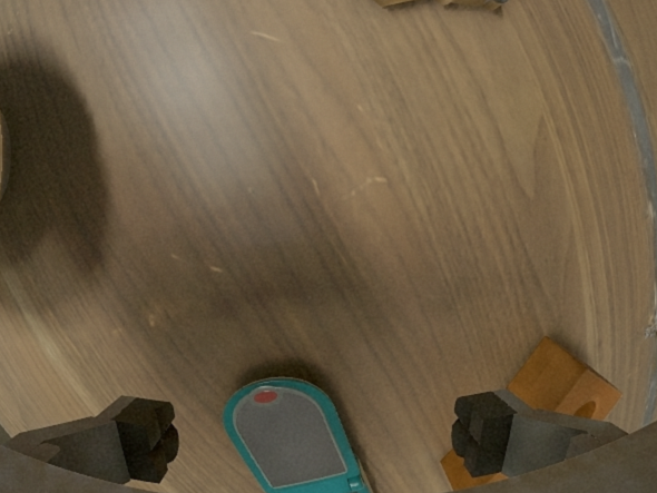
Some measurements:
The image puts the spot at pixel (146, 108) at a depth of 12.3 cm.
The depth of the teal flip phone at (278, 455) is 14.8 cm.
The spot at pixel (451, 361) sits 16.4 cm from the camera.
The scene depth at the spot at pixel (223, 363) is 15.3 cm.
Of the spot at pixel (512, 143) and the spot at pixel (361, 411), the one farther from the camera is the spot at pixel (361, 411).
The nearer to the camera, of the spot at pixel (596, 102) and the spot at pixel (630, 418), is the spot at pixel (596, 102).
